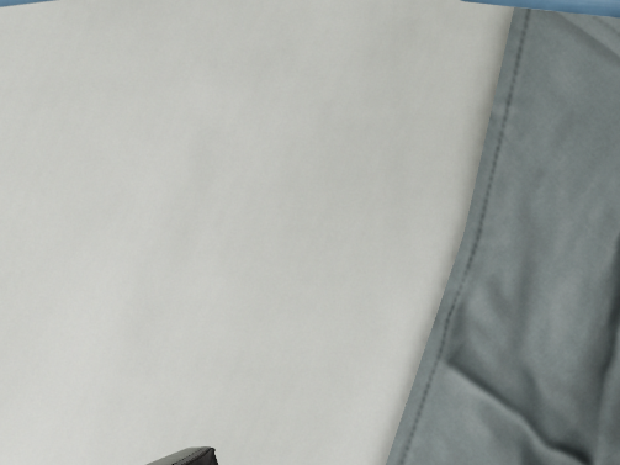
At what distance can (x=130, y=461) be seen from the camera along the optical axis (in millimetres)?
295

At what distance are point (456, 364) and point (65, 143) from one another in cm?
13.4

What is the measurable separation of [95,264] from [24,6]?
7.6cm

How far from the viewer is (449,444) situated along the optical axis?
279 mm

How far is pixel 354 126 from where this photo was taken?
28.1 cm

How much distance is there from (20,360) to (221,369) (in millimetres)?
59

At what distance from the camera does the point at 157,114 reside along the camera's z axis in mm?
284

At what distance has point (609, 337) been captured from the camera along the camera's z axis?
27.5 centimetres

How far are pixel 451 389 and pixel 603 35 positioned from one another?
120 mm

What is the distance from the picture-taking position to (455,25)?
10.91 inches

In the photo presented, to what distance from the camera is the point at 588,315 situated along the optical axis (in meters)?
0.274

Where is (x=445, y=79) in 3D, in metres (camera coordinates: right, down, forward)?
(0.042, -0.047, 0.279)

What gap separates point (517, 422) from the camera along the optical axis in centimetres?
27.6

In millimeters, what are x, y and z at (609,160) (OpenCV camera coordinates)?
(94, -23, 276)

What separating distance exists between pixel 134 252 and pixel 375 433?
9.3 centimetres

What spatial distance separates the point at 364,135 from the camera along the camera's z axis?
28.2cm

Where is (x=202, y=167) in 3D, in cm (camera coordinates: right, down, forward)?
(-3.1, -1.9, 28.5)
